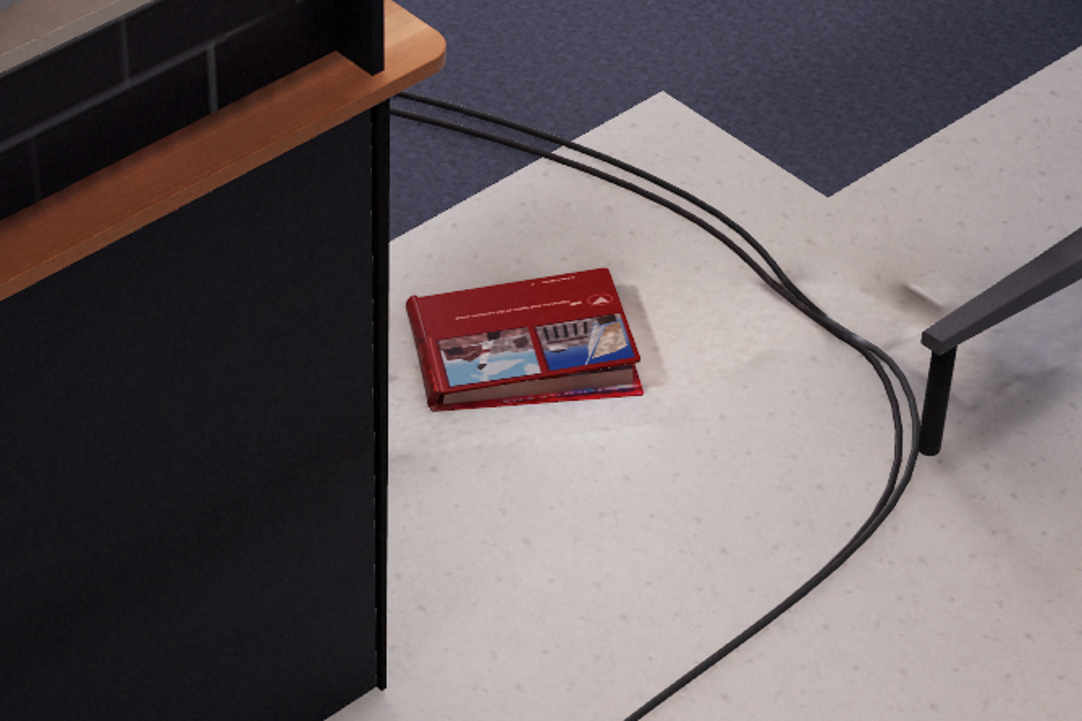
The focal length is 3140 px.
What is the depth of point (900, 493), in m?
2.33
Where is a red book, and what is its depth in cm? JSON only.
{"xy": [579, 354], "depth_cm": 241.0}
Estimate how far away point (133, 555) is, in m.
1.90
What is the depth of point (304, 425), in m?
1.96
